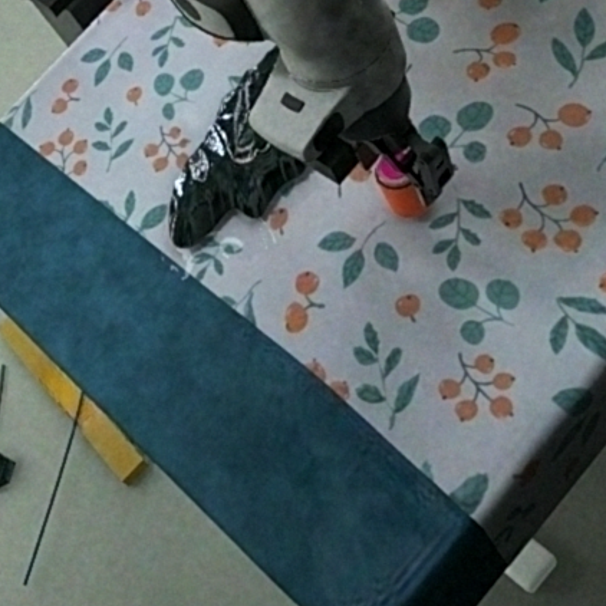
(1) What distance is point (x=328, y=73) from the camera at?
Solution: 30 inches
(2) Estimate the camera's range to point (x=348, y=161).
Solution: 32 inches
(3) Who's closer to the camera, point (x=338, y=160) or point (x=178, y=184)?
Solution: Point (x=338, y=160)
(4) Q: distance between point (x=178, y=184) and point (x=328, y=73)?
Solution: 13 inches
